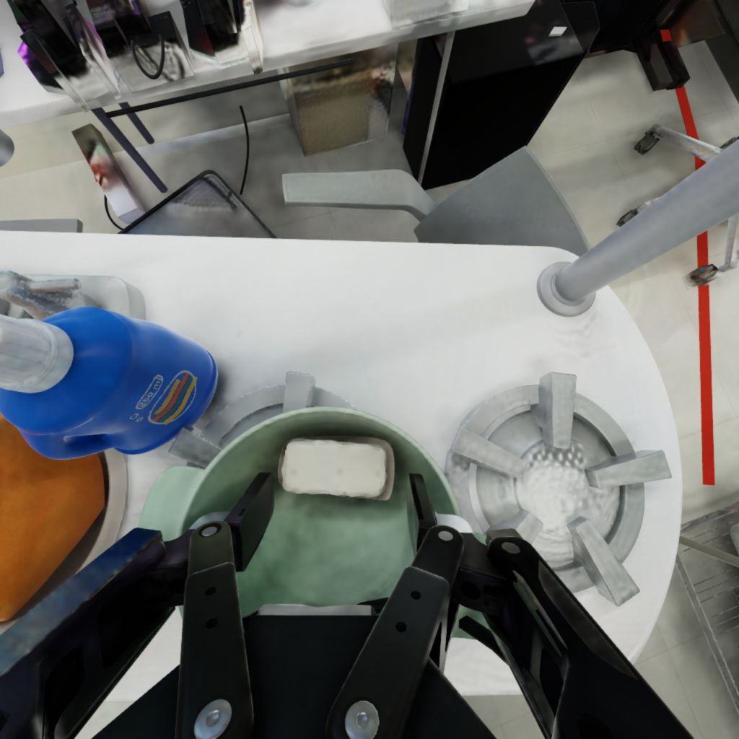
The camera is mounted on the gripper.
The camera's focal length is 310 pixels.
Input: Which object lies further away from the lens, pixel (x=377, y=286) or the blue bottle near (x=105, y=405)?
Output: pixel (x=377, y=286)
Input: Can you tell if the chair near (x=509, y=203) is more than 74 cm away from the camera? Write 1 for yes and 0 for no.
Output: 0
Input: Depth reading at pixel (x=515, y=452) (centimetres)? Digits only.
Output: 20.8
